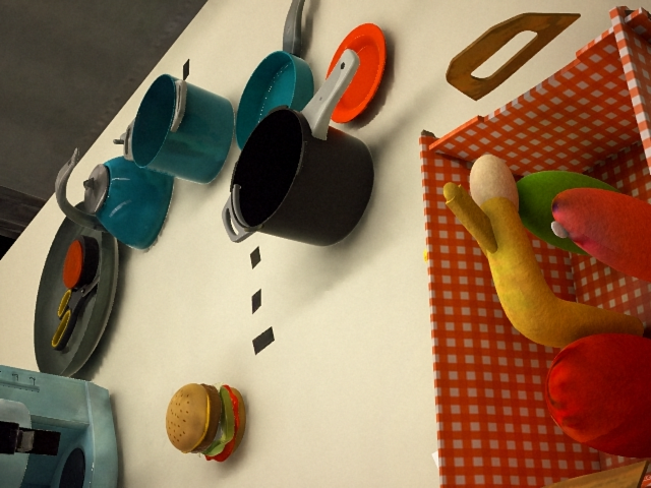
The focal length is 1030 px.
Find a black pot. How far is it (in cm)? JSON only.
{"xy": [301, 179], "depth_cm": 86.2}
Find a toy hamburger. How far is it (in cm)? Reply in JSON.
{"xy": [198, 419], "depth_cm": 97.4}
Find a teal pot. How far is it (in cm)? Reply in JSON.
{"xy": [165, 119], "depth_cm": 124.0}
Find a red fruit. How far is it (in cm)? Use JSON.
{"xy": [583, 218], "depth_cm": 54.7}
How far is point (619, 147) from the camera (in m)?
0.657
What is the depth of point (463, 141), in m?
0.672
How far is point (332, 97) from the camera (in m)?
0.867
